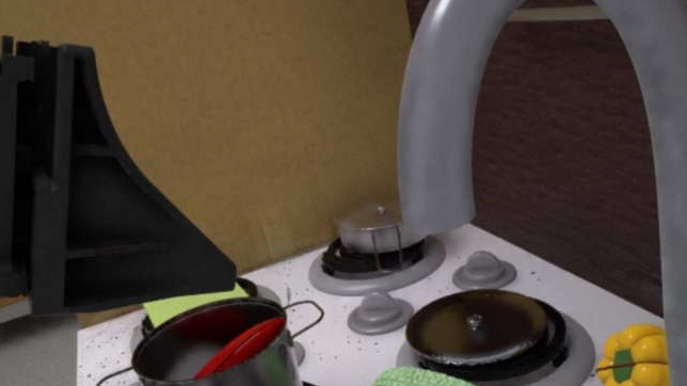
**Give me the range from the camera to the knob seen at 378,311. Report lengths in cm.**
The camera is 51.4 centimetres from the knob seen at 378,311.

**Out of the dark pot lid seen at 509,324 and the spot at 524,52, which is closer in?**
The dark pot lid seen at 509,324 is nearer.

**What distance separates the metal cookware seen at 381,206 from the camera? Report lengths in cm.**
60.9 centimetres or so.

